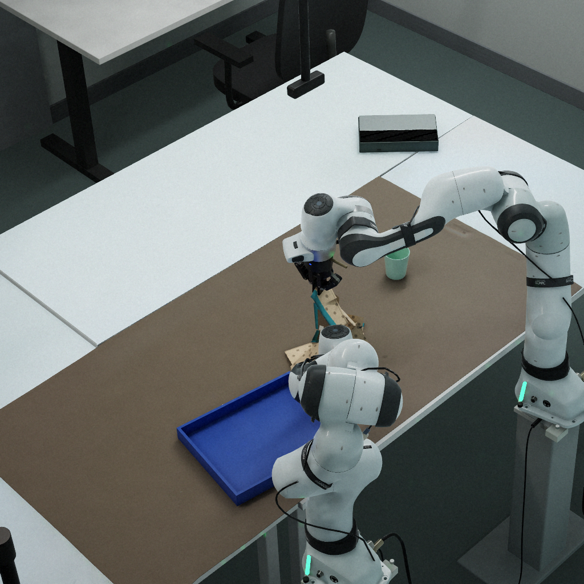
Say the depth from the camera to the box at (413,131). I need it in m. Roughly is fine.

4.6 m

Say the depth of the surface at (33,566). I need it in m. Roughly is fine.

3.3 m

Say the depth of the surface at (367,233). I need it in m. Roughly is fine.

3.3 m

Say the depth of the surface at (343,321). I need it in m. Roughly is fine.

3.6 m

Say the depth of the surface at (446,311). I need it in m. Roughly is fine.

3.9 m

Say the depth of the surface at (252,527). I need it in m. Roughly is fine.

3.4 m

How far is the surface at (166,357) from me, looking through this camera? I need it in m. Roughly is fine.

3.8 m

